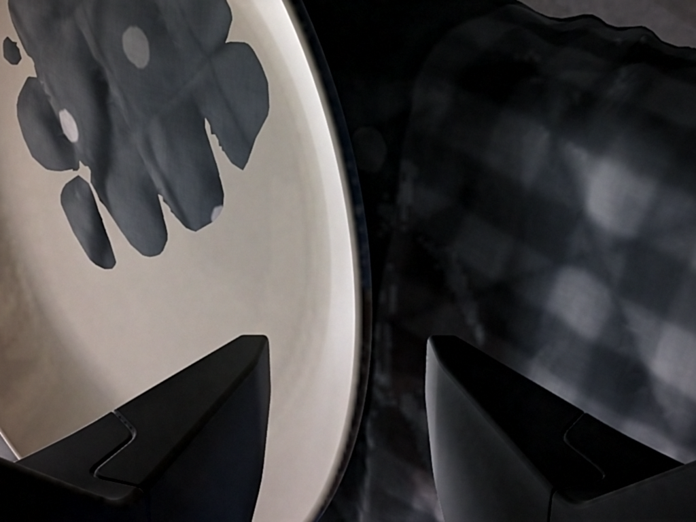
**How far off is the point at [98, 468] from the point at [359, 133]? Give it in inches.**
Approximately 4.0 inches.

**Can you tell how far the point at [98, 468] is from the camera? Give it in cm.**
Approximately 6.5 centimeters.

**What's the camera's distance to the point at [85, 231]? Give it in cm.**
Approximately 22.5 centimeters.

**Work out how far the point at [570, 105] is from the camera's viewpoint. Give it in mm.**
Approximately 128 millimeters.

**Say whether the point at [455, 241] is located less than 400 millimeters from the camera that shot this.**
Yes.

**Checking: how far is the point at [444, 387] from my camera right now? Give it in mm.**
Approximately 95 millimeters.

